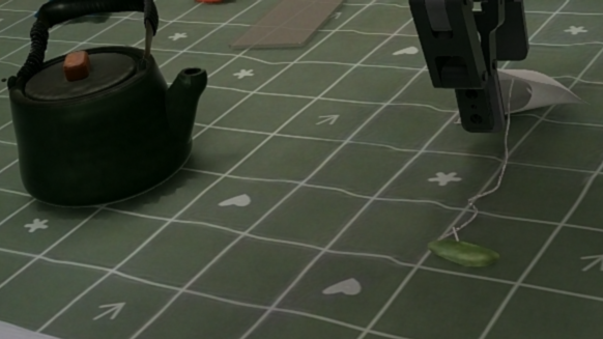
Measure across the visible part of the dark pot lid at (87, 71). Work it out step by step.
True size ≈ 5.8 cm
Opposite edges: (25, 88), (133, 60)
Size in pixels = √((133 - 25)² + (88 - 60)²) = 112 px
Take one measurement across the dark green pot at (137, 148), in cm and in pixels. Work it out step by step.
True size ≈ 9.5 cm
Opposite edges: (10, 103), (197, 103)
Size in pixels = 197 - 10 = 187 px
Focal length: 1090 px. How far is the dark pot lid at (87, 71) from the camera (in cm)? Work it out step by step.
Depth = focal length · true size / size in pixels = 1090 · 5.8 / 112 = 56.4 cm
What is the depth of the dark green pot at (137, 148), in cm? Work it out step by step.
Depth = focal length · true size / size in pixels = 1090 · 9.5 / 187 = 55.4 cm
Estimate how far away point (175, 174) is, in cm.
60.0
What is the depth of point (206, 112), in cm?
66.6
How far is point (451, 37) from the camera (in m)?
0.498
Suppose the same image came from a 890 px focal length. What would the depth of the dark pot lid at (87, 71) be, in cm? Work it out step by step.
Depth = focal length · true size / size in pixels = 890 · 5.8 / 112 = 46.1 cm
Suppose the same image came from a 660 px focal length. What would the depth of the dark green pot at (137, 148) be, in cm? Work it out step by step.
Depth = focal length · true size / size in pixels = 660 · 9.5 / 187 = 33.5 cm
